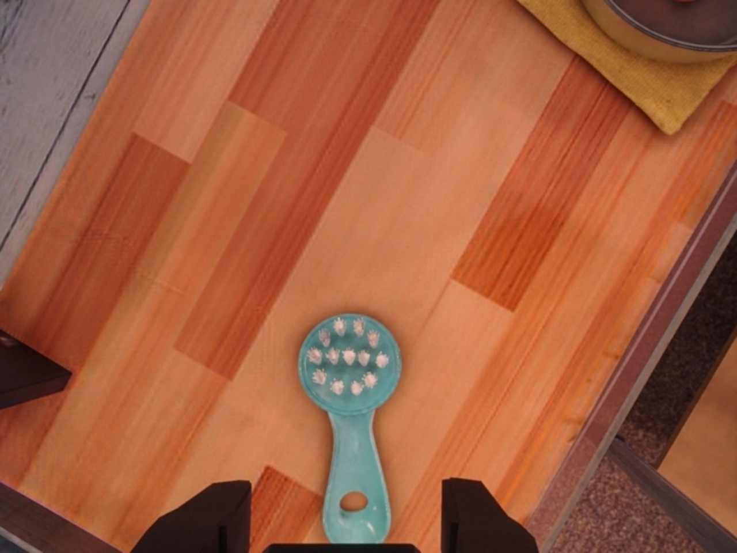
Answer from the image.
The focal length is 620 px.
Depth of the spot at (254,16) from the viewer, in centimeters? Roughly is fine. approx. 26 cm
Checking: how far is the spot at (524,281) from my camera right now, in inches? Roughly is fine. approx. 10 in
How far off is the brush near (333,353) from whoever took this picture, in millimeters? approx. 232 mm
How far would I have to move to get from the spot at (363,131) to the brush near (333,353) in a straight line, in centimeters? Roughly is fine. approx. 9 cm
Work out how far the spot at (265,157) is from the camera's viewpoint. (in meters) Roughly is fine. approx. 0.26 m
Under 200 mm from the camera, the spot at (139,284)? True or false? false
